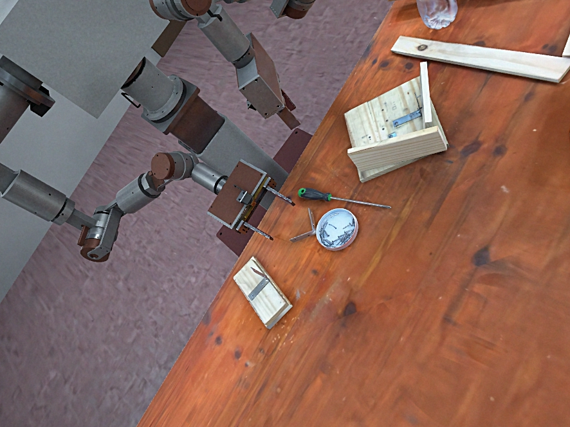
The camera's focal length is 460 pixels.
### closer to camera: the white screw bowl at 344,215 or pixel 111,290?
the white screw bowl at 344,215

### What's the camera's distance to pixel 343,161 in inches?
42.9 inches

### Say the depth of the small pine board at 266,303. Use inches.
39.3 inches

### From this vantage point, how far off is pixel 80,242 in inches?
46.8 inches

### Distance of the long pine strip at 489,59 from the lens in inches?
38.9 inches

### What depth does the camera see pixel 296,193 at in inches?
44.3 inches

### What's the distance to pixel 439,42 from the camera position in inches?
42.4 inches

